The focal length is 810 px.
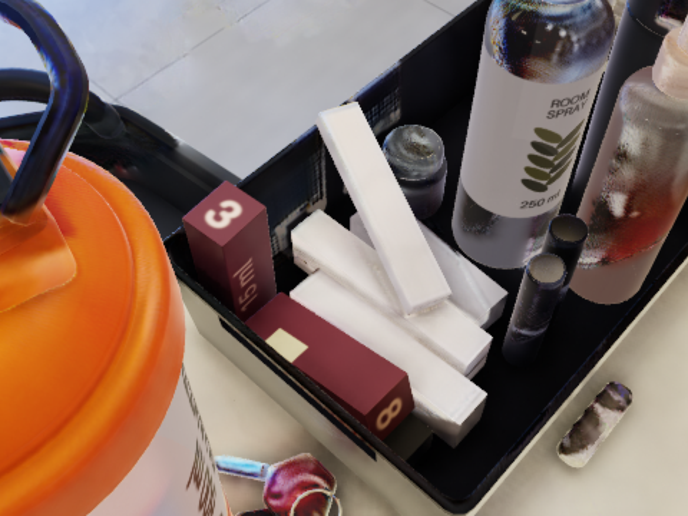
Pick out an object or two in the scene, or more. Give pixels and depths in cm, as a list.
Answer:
- spray bottle [667,129]: 28.6 cm
- mottled hair clip [595,413]: 34.3 cm
- black vial [531,333]: 33.4 cm
- white slim box [356,141]: 35.9 cm

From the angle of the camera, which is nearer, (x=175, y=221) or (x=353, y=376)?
(x=353, y=376)

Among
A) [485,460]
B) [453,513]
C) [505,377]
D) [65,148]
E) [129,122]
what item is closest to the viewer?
[65,148]

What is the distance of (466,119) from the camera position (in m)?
0.447

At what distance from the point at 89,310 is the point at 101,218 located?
0.075 ft

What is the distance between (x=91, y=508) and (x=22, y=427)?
2.3 cm

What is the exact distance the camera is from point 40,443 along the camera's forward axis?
5.49 inches

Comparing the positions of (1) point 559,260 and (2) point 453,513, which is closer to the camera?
(2) point 453,513

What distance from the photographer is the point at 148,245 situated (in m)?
0.166

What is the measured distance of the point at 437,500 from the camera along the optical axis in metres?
0.267

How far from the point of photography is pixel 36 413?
5.48 inches

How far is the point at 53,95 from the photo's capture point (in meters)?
0.125

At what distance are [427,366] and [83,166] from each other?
191 mm

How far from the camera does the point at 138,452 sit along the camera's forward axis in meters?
0.156

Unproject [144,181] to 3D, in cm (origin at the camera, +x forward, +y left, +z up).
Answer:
(80.0, 19.7, 7.6)

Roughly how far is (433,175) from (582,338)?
10.2 centimetres

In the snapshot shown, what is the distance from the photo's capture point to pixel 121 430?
0.147 metres

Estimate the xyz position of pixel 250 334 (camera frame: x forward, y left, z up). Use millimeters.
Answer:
(305, 35, -29)
